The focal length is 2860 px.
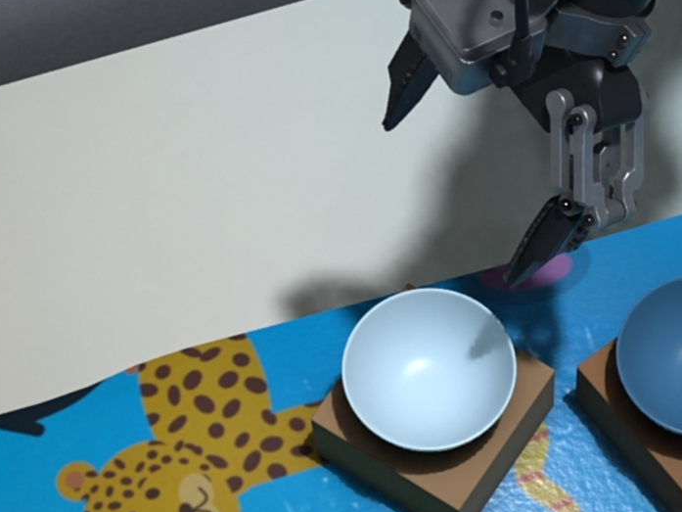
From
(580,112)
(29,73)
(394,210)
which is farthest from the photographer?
(29,73)

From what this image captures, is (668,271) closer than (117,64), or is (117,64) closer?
(668,271)

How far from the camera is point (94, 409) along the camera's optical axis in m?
1.380

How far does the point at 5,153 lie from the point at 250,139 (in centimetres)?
14.6

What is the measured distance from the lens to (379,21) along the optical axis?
1713 mm

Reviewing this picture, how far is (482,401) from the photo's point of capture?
1.309 meters

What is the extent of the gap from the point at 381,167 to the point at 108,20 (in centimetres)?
20.2

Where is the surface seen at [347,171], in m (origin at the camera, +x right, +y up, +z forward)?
(0.004, 0.049, 1.673)

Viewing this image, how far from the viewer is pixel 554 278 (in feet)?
4.575

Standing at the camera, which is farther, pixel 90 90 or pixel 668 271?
pixel 90 90

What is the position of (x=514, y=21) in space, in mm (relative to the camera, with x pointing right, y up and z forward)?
(67, 91, 1113)

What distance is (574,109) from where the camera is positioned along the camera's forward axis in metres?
1.152

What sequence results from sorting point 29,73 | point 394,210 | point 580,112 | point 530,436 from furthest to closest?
point 29,73
point 394,210
point 530,436
point 580,112

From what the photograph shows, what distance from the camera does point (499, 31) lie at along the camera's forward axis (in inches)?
43.70

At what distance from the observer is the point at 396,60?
1237 mm

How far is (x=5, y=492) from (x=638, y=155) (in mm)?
371

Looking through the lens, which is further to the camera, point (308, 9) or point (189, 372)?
point (308, 9)

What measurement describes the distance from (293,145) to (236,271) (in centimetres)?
8.7

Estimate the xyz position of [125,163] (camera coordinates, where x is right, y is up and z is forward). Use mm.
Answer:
(-127, 54, 1683)

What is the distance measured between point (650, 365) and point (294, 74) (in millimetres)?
451

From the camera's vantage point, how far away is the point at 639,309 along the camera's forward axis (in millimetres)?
1302

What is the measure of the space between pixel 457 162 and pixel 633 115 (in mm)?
511

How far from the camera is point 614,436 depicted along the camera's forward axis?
133.9cm
